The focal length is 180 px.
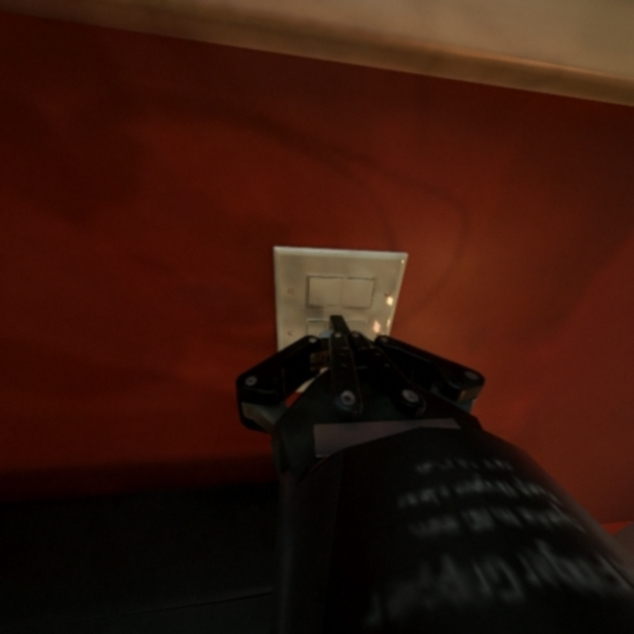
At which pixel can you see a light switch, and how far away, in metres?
[357, 288], 0.174 metres

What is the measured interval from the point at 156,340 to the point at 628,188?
1.557 ft

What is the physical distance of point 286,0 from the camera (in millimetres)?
98

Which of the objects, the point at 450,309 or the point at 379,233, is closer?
the point at 379,233

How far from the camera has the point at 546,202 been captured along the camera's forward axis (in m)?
0.167

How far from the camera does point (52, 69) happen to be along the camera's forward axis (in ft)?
0.367

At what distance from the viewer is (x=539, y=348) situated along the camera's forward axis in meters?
0.240

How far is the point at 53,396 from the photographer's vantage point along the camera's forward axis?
0.680ft

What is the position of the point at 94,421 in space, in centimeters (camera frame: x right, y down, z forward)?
(-27.5, 12.9, 22.7)

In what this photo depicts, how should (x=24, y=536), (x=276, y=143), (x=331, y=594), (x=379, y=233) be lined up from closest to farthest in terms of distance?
(x=331, y=594), (x=276, y=143), (x=379, y=233), (x=24, y=536)

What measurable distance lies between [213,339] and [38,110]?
18.8cm

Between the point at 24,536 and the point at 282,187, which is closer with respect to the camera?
the point at 282,187

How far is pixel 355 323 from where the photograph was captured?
7.54 inches

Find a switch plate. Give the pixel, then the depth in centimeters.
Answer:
(295, 309), 18.2 centimeters

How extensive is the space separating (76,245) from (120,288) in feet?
0.135

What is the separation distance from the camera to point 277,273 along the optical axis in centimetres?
16.7

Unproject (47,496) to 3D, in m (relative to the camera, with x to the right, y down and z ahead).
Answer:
(-0.410, 0.273, 0.279)

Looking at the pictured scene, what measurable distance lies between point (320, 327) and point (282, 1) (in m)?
0.203

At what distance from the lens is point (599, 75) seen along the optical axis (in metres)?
0.122
